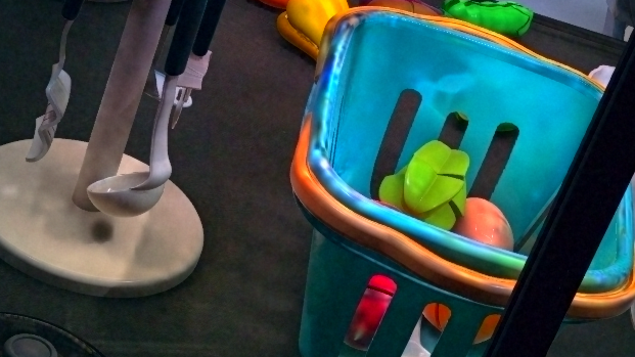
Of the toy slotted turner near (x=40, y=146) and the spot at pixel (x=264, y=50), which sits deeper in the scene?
That would be the spot at pixel (x=264, y=50).
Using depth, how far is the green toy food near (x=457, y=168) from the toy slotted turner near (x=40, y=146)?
roughly 10.0 inches
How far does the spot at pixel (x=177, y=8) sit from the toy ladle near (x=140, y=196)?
Around 4.1 inches, point to point.
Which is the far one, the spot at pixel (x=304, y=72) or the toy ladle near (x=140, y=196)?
Looks like the spot at pixel (x=304, y=72).
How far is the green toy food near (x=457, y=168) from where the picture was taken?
45.2 inches from the camera.
